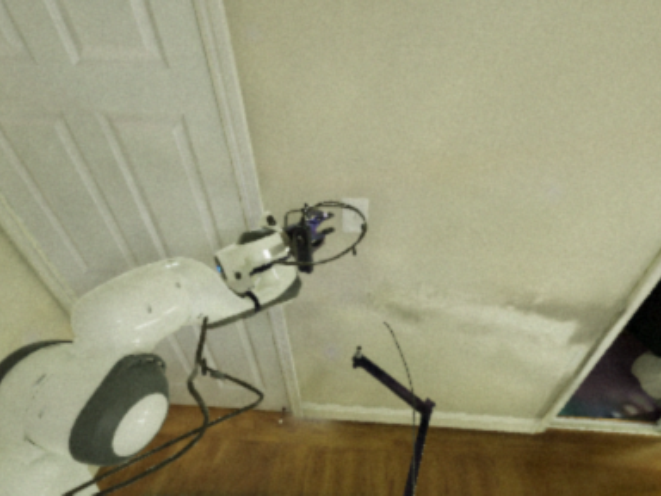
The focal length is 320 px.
does the spot at pixel 221,476 exceed 3 m in distance from the camera
Return JSON.
Answer: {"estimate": false}
I need to know: is the spot at pixel 370,55 over 0.59 m from the camera? Return JSON.
Answer: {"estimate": true}
How far away from the viewer does the spot at pixel 147,350 sit? I need it in meters. Return JSON.
Answer: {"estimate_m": 0.45}
I need to know which is nearer the camera, the spot at pixel 264,372 or the spot at pixel 126,167. Return JSON.
Answer: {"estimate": "spot at pixel 126,167"}
the camera and the spot at pixel 185,412 more than 0.93 m apart? Return JSON.
Answer: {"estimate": true}
For the log: distance between the spot at pixel 355,414 and the spot at pixel 370,55? I need it in meters. Return JSON.
Answer: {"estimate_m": 1.70}
What's the depth of the spot at pixel 355,414 in this frame? I need it in meters. Return JSON.
Answer: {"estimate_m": 1.75}
